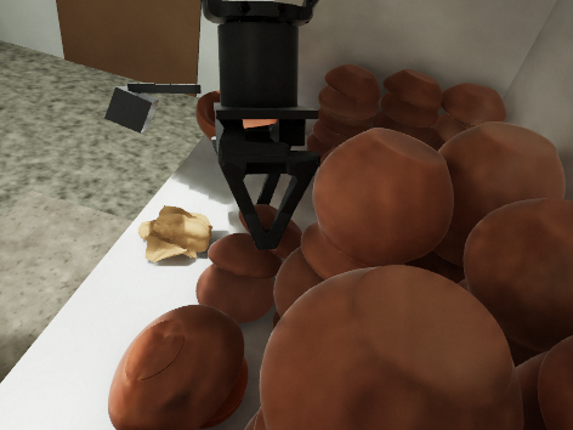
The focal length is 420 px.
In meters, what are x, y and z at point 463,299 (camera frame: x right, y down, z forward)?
(0.061, 0.029, 0.143)

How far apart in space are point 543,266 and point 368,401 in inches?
4.80

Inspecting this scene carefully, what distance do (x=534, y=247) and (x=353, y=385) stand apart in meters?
0.126

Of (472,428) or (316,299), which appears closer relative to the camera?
(472,428)

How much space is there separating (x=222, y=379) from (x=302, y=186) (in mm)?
132

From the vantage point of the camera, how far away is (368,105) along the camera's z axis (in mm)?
455

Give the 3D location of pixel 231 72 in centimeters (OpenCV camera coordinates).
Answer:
(-3.7, -9.6, 28.3)

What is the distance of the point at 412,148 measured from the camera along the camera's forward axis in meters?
0.239

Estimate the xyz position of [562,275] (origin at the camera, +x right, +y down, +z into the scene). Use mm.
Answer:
(123, 27, 184)

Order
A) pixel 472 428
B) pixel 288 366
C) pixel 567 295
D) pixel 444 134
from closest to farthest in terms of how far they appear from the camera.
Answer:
1. pixel 472 428
2. pixel 288 366
3. pixel 567 295
4. pixel 444 134

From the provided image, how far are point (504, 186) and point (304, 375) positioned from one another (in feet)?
0.636

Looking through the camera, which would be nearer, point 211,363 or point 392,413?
point 392,413

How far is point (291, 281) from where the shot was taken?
0.269m

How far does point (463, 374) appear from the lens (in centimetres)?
11.8

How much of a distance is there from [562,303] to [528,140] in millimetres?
132

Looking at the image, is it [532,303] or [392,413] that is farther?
[532,303]

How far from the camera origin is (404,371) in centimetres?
11.5

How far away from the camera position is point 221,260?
0.323 m

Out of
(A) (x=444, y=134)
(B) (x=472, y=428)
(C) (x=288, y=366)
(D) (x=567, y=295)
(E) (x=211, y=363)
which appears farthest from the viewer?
(A) (x=444, y=134)

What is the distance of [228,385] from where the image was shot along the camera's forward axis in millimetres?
226

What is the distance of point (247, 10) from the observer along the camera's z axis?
10.57 inches

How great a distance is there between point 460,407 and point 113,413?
19.0cm

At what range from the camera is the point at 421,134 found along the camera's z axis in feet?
1.489
